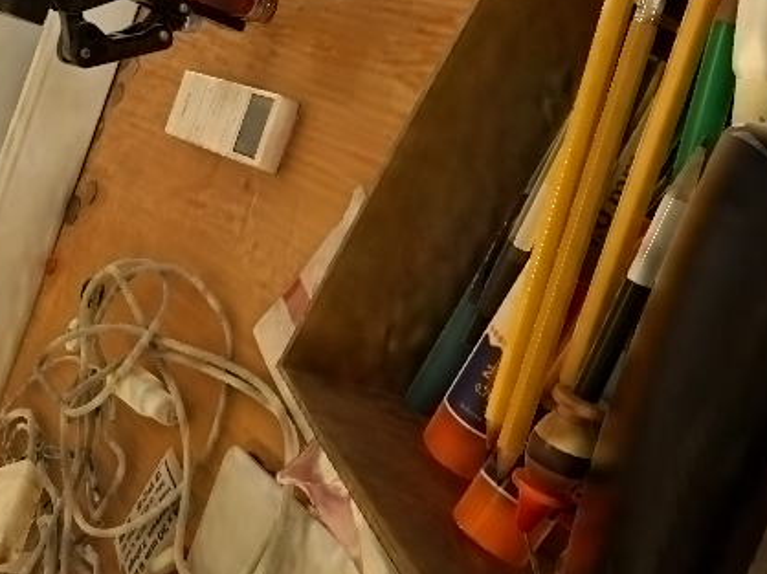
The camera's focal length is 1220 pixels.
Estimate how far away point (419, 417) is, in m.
0.44
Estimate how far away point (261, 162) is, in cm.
66.6
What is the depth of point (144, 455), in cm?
71.3
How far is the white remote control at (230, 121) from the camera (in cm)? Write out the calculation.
Actual span ≈ 4.1 cm
Opposite edges: (220, 153), (243, 86)
Apparent span = sqrt((243 - 220)^2 + (153 - 86)^2) = 71 px
Distance from the camera = focal length * actual span / apparent span = 1220 * 4.1 / 71 = 70.5 cm
